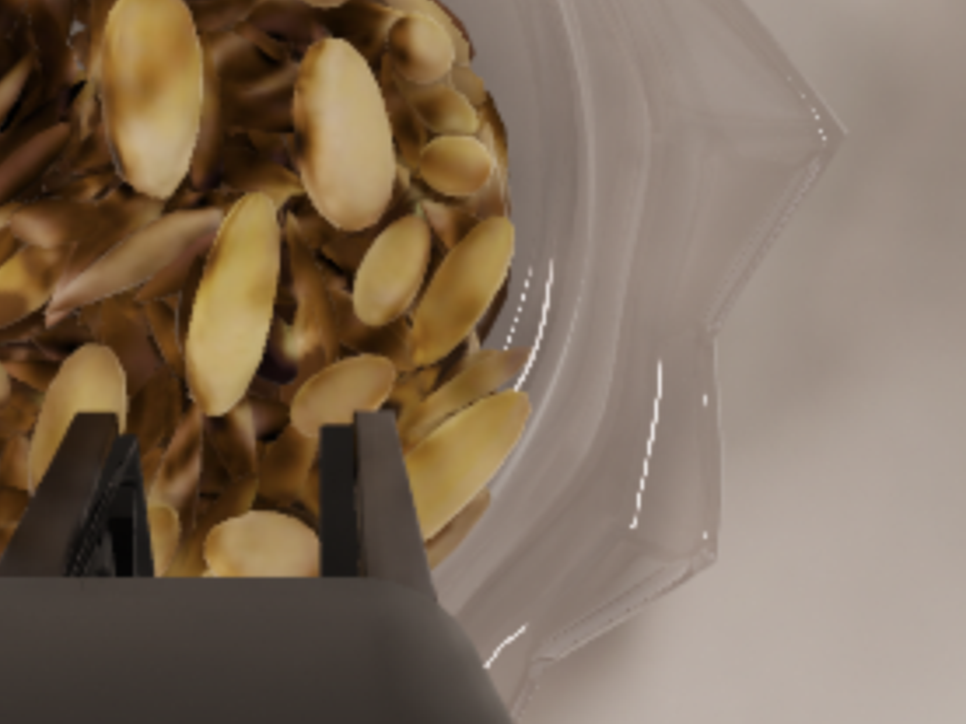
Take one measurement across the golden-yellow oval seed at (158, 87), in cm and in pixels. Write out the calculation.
Physical span ≈ 1.2 cm
Edges: (102, 87), (202, 87)
Apparent span = 202 - 102 = 100 px
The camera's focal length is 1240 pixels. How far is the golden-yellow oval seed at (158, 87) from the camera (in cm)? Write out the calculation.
Distance from the camera = focal length × physical span / apparent span = 1240 × 1.2 / 100 = 14.9 cm
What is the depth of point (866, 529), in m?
0.19
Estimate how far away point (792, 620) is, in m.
0.20
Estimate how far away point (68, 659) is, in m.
0.02
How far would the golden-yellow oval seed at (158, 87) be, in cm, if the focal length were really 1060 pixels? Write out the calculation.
Distance from the camera = focal length × physical span / apparent span = 1060 × 1.2 / 100 = 12.7 cm
